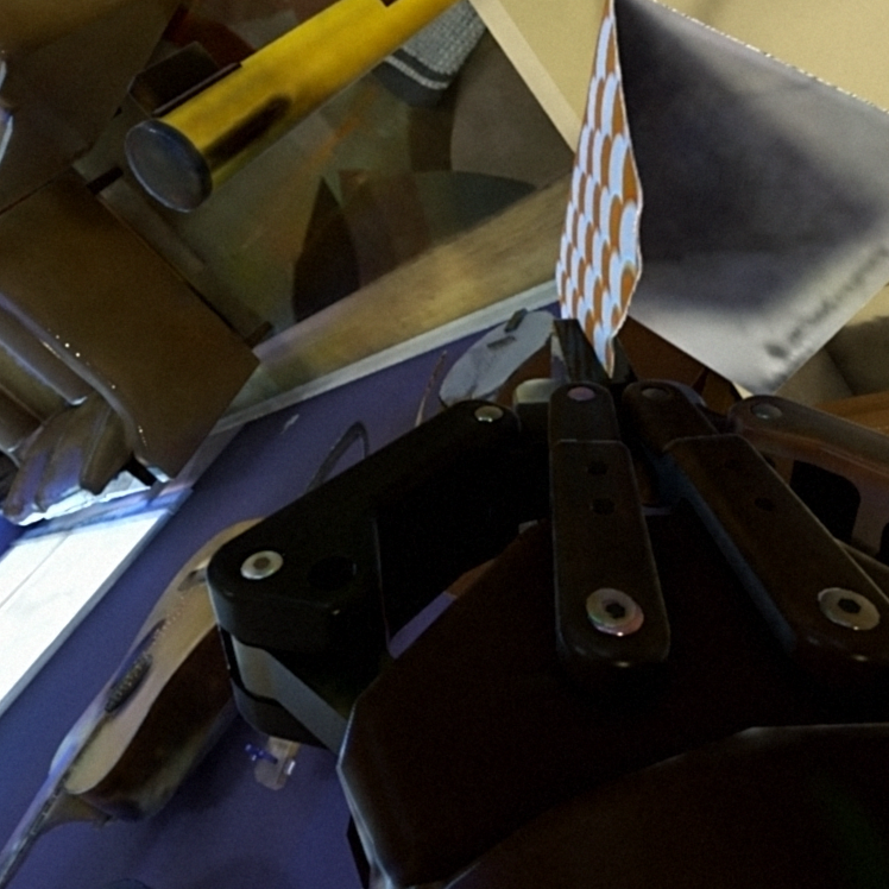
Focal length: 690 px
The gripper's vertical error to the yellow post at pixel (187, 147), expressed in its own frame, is one centimetre up.
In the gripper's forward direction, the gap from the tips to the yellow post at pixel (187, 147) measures thirty-two centimetres.
